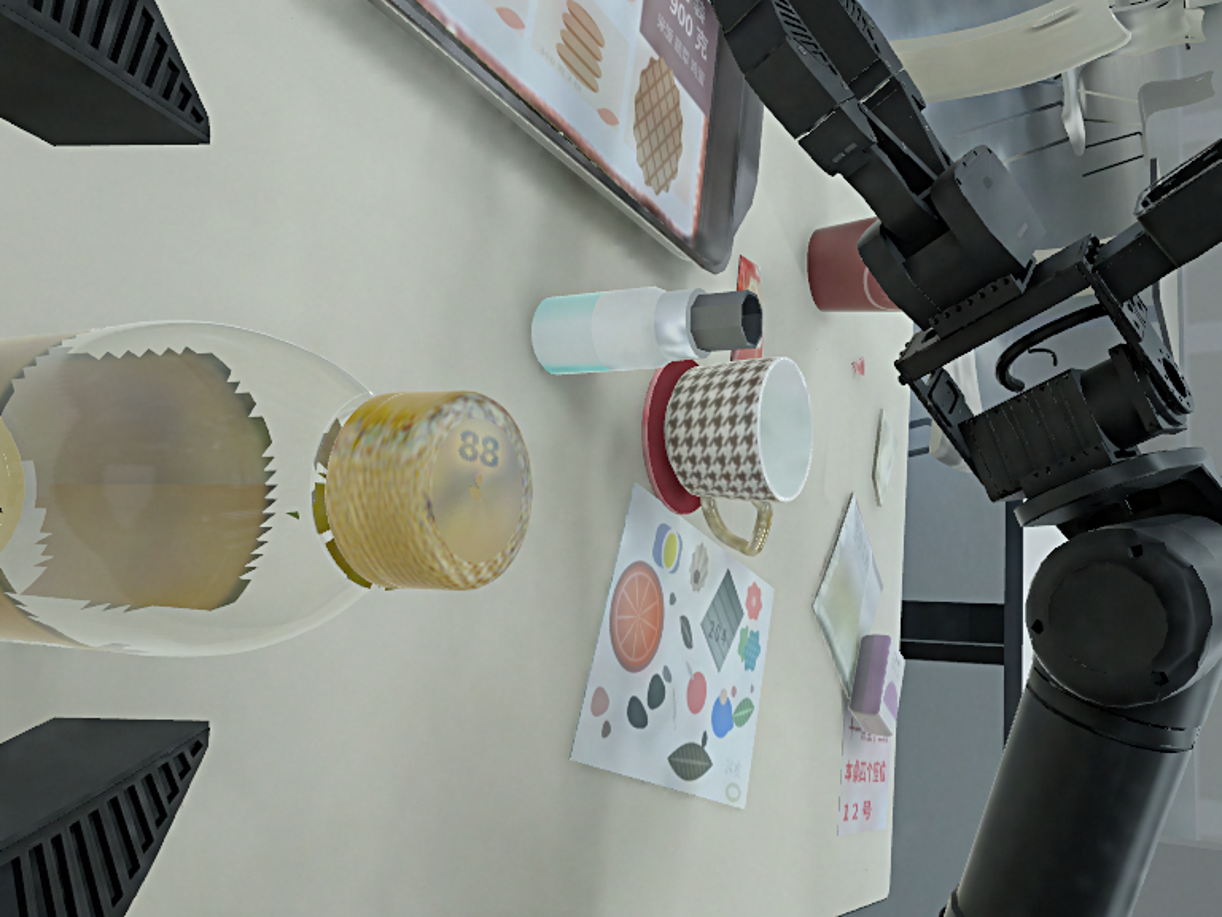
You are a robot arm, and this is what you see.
how wide is the small bottle at (705, 317), more than 2 centimeters? Reply YES or NO. YES
What's nearer the camera in this picture, the dark gray serving tray at (737, 136) or the small bottle at (705, 317)? Answer in a sentence. The small bottle sits closer.
Between the notice and the colourful printed sheet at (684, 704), which is at greater depth? Answer in a sentence. The notice is more distant.
